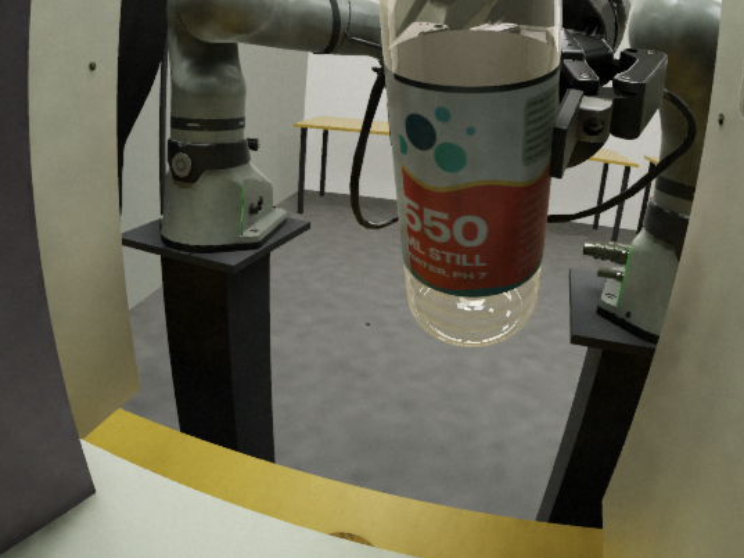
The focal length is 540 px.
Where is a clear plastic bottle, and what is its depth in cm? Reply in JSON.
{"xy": [441, 45], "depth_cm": 15.0}
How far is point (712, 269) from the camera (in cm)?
27.5
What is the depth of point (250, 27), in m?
0.605
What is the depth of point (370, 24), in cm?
77.9
